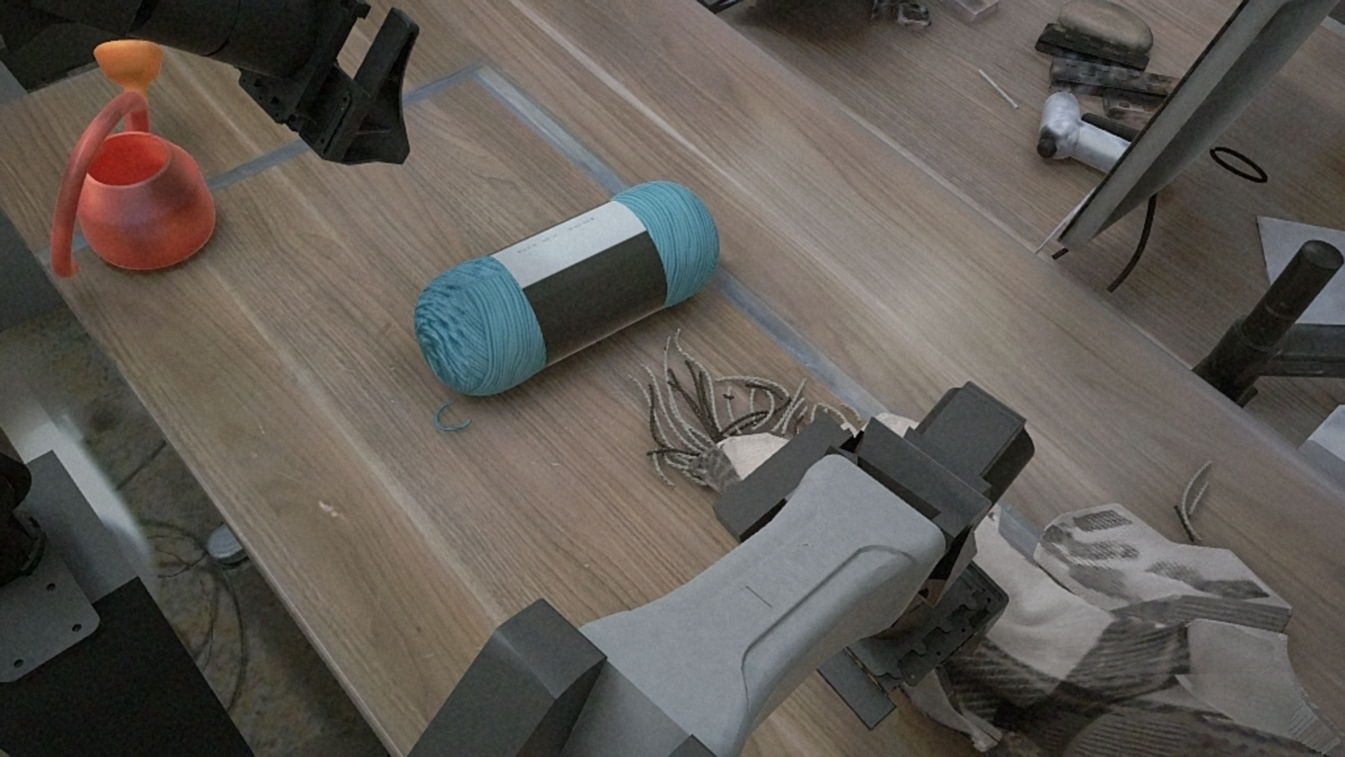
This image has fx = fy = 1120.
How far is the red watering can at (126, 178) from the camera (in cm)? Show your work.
Actual size ~ 20.3 cm
Edges: (111, 40), (136, 269)
Size in pixels = sqrt((136 - 111)**2 + (269 - 40)**2) = 230 px
Depth = focal length * actual size / size in pixels = 1120 * 20.3 / 230 = 98.9 cm
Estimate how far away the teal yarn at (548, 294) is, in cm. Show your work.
Actual size ~ 26.9 cm
Edges: (423, 357), (710, 213)
Size in pixels = sqrt((710 - 423)**2 + (357 - 213)**2) = 321 px
Depth = focal length * actual size / size in pixels = 1120 * 26.9 / 321 = 93.9 cm
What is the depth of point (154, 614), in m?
0.860
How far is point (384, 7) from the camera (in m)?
1.232
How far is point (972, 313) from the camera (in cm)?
103.4
